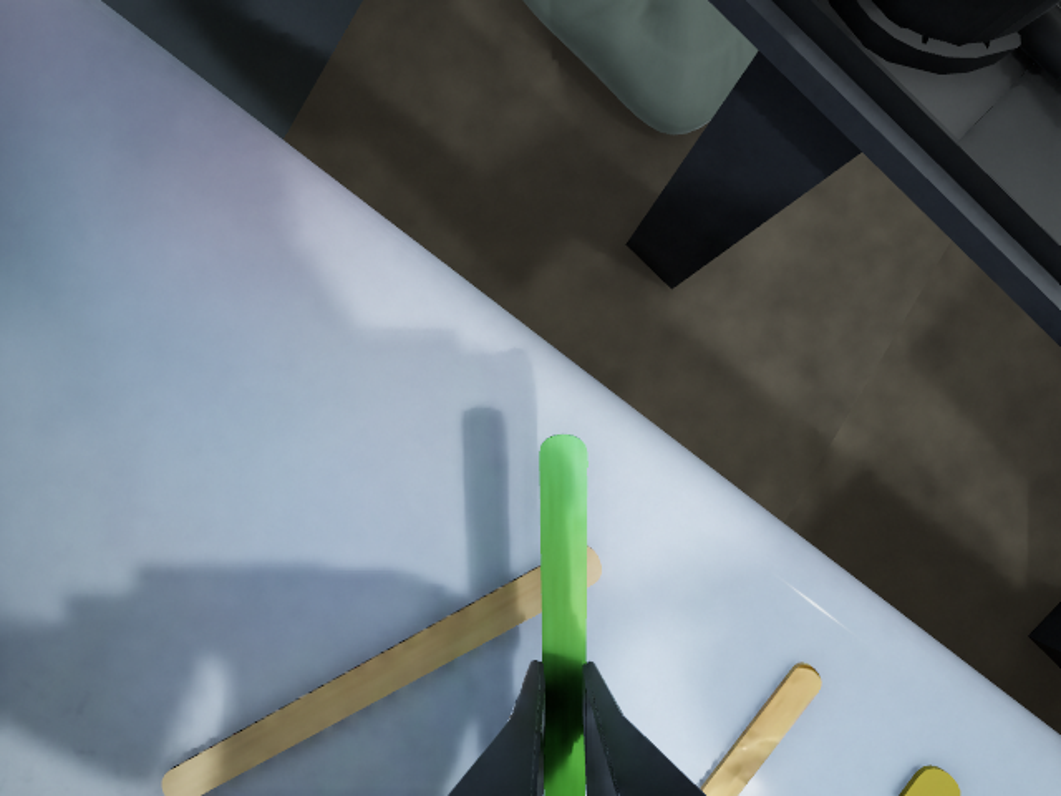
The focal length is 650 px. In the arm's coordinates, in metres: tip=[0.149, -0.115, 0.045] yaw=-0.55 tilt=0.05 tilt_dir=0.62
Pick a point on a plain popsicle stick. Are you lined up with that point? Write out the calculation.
Plain popsicle stick: pixel (312, 705)
Spot straight below the gripper: (557, 669)
Gap right in the image ≈ -0.070 m
Gap up in the image ≈ -0.009 m
Image right, in the arm's axes = (cos(yaw), sin(yaw)) = (cos(-0.55), sin(-0.55)) = (0.853, -0.523)
Image up, in the arm's axes = (-sin(yaw), cos(yaw)) = (0.523, 0.853)
Move = gap right × image right + gap up × image up = -0.070 × (0.853, -0.523) + (-0.009) × (0.523, 0.853) = (-0.064, 0.029) m
New position = tip + move = (0.149, -0.115) + (-0.064, 0.029) = (0.085, -0.086) m
Length of the move = √((-0.064)² + 0.029²) = 0.070 m
Lined up (within 0.02 m)? 0.070 ≥ 0.02, so no
